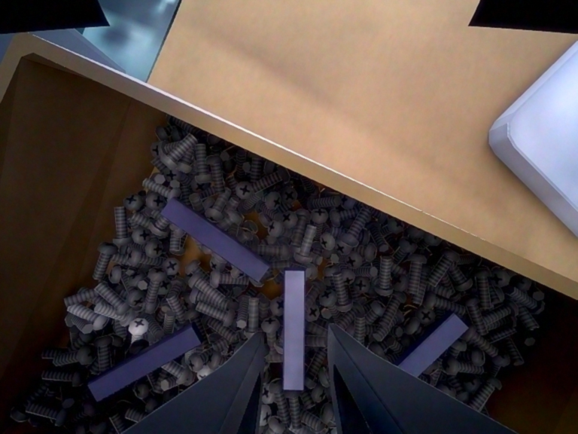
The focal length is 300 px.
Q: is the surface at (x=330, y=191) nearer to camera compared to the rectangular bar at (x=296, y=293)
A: no
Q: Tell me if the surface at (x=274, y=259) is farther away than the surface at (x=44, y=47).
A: yes
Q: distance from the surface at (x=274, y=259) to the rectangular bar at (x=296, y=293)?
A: Straight line: 0.020 m.
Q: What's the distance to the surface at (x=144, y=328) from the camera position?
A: Approximately 0.137 m.
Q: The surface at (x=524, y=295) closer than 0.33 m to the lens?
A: yes
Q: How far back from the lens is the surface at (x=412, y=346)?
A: Its depth is about 0.130 m.
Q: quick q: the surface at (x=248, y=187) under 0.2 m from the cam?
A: yes
